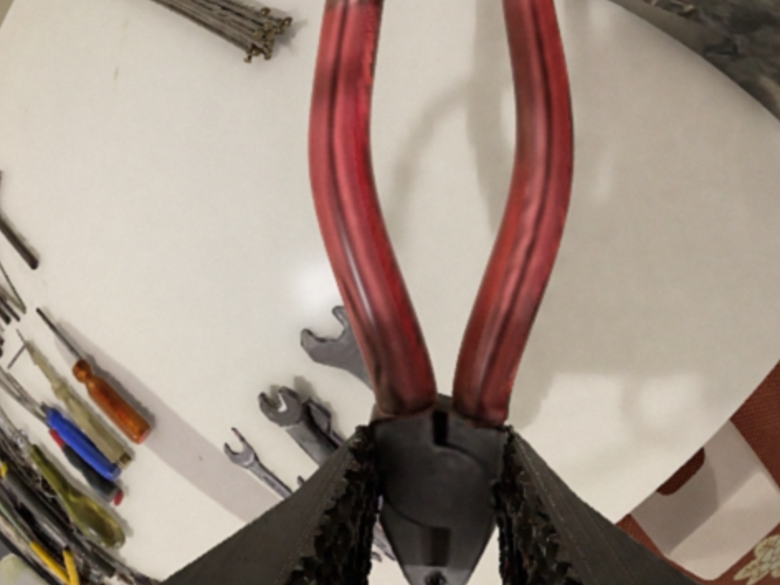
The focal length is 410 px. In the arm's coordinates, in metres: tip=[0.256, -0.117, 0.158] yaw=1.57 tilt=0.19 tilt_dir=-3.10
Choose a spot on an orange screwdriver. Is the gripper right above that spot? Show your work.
Orange screwdriver: at (133, 418)
Spot straight below the gripper: (441, 332)
Error right in the image ≈ -0.183 m
Error up in the image ≈ -0.053 m
Image right, in the arm's axes = (cos(yaw), sin(yaw)) = (cos(1.57), sin(1.57)) = (0.001, 1.000)
Image up, in the arm's axes = (-sin(yaw), cos(yaw)) = (-1.000, 0.001)
Move = error right × image right + error up × image up = -0.183 × (0.001, 1.000) + (-0.053) × (-1.000, 0.001) = (0.053, -0.183) m
Target = tip + move = (0.256, -0.117) + (0.053, -0.183) = (0.309, -0.300) m
Length of the move = √(0.053² + (-0.183)²) = 0.191 m
Lined up (within 0.02 m)? 0.191 ≥ 0.02, so no
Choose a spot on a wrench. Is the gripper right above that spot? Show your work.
Wrench: at (285, 415)
Spot straight below the gripper: (441, 332)
Error right in the image ≈ -0.076 m
Error up in the image ≈ -0.040 m
Image right, in the arm's axes = (cos(yaw), sin(yaw)) = (cos(1.57), sin(1.57)) = (0.001, 1.000)
Image up, in the arm's axes = (-sin(yaw), cos(yaw)) = (-1.000, 0.001)
Move = error right × image right + error up × image up = -0.076 × (0.001, 1.000) + (-0.040) × (-1.000, 0.001) = (0.040, -0.076) m
Target = tip + move = (0.256, -0.117) + (0.040, -0.076) = (0.296, -0.193) m
Length of the move = √(0.040² + (-0.076)²) = 0.086 m
Lined up (within 0.02 m)? 0.086 ≥ 0.02, so no
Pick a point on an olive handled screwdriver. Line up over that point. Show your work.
Olive handled screwdriver: at (91, 521)
Spot straight below the gripper: (441, 332)
Error right in the image ≈ -0.276 m
Error up in the image ≈ -0.153 m
Image right, in the arm's axes = (cos(yaw), sin(yaw)) = (cos(1.57), sin(1.57)) = (0.001, 1.000)
Image up, in the arm's axes = (-sin(yaw), cos(yaw)) = (-1.000, 0.001)
Move = error right × image right + error up × image up = -0.276 × (0.001, 1.000) + (-0.153) × (-1.000, 0.001) = (0.153, -0.276) m
Target = tip + move = (0.256, -0.117) + (0.153, -0.276) = (0.409, -0.393) m
Length of the move = √(0.153² + (-0.276)²) = 0.316 m
Lined up to begin with (within 0.02 m)? 0.316 ≥ 0.02, so no
